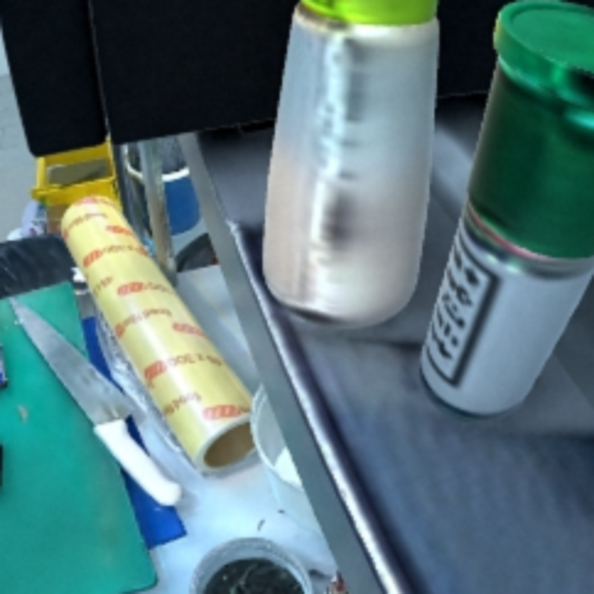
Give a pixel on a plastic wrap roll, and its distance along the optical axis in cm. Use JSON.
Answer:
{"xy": [163, 376], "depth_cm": 67.0}

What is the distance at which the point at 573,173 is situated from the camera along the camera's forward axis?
2.82 inches

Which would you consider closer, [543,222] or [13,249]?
[543,222]

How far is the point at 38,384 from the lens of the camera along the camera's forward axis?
73.3 cm

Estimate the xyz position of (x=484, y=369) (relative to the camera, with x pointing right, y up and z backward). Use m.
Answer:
(0.035, -0.014, -0.108)

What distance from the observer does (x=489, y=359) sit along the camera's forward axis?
0.347ft

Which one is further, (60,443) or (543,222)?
(60,443)

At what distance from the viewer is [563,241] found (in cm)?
8.0

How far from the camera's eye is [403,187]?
0.382ft

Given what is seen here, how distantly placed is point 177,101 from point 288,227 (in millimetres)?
58

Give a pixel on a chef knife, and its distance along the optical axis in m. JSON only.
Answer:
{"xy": [121, 443], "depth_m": 0.667}

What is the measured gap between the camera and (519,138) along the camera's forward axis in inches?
2.92

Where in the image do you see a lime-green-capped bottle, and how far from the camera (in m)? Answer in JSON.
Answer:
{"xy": [339, 281], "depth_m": 0.129}

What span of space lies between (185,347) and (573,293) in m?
0.623

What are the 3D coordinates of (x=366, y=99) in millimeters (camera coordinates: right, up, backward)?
(12, 36, -101)

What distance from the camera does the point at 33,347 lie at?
30.39 inches

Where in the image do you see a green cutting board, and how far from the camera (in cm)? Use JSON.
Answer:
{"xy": [62, 494], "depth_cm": 63.4}

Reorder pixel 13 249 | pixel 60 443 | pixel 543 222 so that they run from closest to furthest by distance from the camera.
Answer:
1. pixel 543 222
2. pixel 60 443
3. pixel 13 249

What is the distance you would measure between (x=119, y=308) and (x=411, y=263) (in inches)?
25.81

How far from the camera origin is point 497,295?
0.094m

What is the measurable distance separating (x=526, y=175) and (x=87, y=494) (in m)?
0.674
